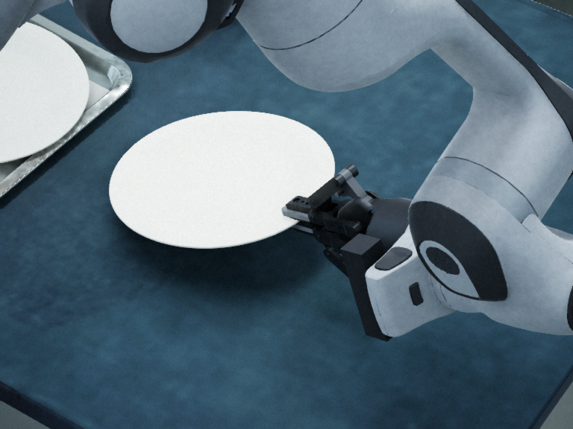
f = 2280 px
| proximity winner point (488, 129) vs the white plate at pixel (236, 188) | point (488, 129) |
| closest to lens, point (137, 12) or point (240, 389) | point (137, 12) |
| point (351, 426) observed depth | 1.97 m |
